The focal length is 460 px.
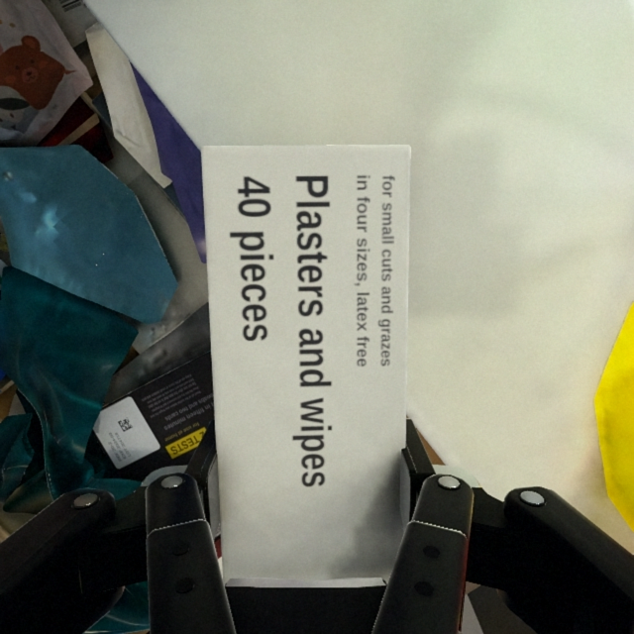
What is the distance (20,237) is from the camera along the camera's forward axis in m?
0.360

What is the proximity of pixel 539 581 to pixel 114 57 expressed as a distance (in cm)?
39.9

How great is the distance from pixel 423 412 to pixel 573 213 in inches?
4.92

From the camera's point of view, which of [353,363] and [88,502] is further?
[353,363]

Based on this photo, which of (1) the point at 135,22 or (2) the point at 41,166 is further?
(2) the point at 41,166

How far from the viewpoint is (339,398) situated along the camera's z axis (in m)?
0.131

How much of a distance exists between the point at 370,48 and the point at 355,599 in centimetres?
21.7

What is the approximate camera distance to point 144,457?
409mm

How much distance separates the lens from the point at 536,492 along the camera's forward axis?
10.7 centimetres

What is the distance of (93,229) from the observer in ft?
1.201

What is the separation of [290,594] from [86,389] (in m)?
0.343

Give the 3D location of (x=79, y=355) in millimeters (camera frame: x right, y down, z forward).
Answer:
(-196, 31, 380)

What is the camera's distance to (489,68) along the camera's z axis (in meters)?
0.213

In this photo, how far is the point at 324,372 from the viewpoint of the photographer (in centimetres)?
12.9

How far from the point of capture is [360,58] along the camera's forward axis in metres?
0.212

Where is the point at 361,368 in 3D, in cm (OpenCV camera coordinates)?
(1.2, 1.4, 13.0)

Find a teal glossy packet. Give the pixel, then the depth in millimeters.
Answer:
(67, 195), 357 millimeters

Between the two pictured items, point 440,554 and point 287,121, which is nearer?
point 440,554
